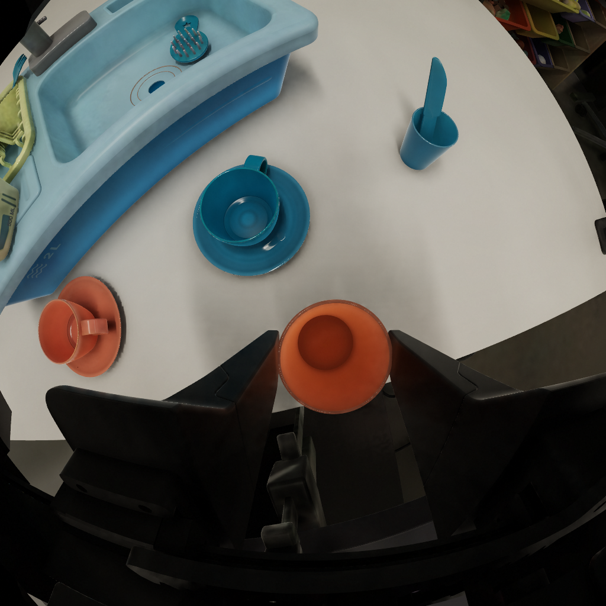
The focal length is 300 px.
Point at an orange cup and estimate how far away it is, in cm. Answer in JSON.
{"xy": [325, 356], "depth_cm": 15.2}
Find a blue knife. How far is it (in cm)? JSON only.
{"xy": [434, 91], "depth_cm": 17.3}
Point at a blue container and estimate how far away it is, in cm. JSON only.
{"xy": [239, 193], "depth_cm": 23.0}
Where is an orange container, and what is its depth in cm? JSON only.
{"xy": [58, 337], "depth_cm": 22.1}
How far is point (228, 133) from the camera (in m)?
0.245
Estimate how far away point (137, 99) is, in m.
0.208
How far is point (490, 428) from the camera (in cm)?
4.7
